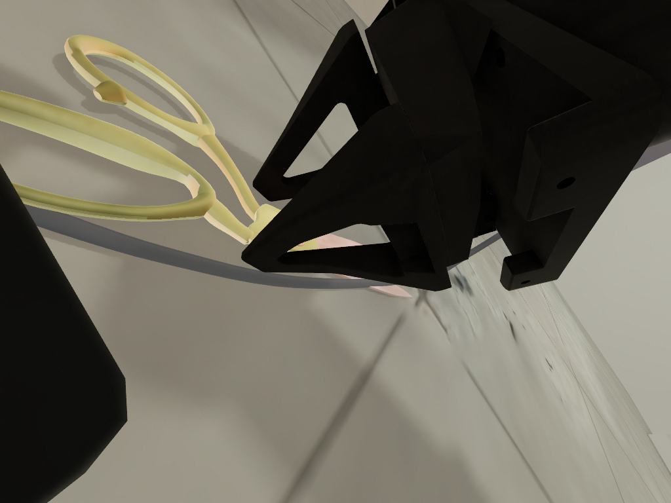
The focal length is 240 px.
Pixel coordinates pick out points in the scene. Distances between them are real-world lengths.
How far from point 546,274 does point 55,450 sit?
11.8 centimetres

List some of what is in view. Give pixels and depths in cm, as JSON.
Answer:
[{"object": "yellow handled scissors", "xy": [61, 127], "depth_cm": 7.7}]

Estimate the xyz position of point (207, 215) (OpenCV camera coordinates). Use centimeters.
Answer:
(-5.5, -1.5, 10.1)

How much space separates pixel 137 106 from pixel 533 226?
154mm

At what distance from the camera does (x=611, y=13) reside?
0.157 feet

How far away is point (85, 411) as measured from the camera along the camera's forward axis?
0.047 metres

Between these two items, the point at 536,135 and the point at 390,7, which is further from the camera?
the point at 390,7

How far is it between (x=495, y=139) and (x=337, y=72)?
5.9 centimetres

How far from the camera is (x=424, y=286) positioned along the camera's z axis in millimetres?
90

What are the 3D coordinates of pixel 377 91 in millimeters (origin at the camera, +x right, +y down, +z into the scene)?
(17, -63, 93)

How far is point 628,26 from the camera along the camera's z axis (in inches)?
1.86

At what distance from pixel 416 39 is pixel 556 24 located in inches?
1.16

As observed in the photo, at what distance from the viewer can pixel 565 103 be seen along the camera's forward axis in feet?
0.121

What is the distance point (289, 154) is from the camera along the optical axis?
109 mm

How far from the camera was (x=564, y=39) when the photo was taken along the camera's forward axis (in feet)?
0.127

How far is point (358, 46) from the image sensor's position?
0.081 meters

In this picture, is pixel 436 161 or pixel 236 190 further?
pixel 236 190

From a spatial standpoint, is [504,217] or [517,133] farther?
[504,217]
